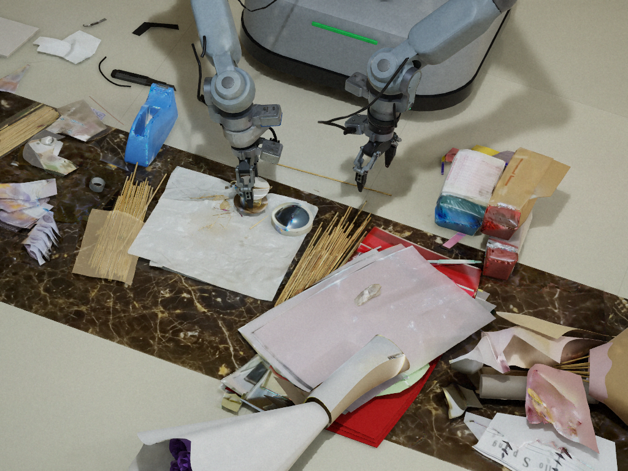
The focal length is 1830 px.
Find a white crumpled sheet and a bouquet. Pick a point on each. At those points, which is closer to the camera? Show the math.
White crumpled sheet: at (235, 257), depth ≈ 392.2 cm
Bouquet: at (265, 443), depth ≈ 339.2 cm
Comparison: 339.2 < 392.2
Answer: bouquet
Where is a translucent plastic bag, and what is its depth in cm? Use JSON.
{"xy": [94, 126], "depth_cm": 416.7}
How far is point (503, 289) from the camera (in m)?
3.941
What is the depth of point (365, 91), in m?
3.722
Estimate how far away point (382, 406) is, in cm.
365.3
